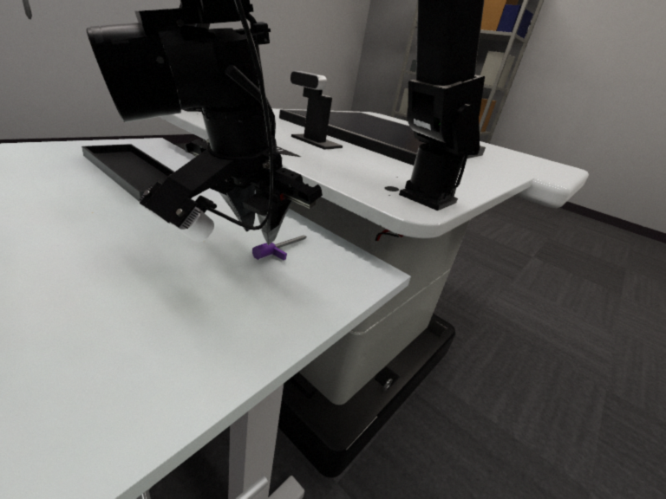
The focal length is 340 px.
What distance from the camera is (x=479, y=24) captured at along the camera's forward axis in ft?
1.126

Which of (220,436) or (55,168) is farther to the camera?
(220,436)

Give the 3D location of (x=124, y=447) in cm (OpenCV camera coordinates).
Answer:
(-12.9, 12.2, 20.7)

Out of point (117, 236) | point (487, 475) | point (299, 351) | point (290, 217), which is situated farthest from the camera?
point (487, 475)

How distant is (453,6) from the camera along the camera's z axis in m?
0.320

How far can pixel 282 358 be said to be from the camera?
288 mm

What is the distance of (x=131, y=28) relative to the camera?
0.226 m

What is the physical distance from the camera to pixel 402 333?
103.3 cm

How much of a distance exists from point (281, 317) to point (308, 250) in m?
0.140

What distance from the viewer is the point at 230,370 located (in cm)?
26.8

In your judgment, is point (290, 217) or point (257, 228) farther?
point (290, 217)

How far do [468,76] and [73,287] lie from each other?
0.462 metres

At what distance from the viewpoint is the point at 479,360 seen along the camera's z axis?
1.297m

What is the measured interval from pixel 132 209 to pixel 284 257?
0.792 ft

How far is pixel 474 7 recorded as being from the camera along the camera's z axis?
33.0 cm

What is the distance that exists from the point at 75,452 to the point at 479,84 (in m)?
0.476

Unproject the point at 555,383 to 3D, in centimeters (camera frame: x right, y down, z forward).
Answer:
(83.5, 50.3, 126.0)
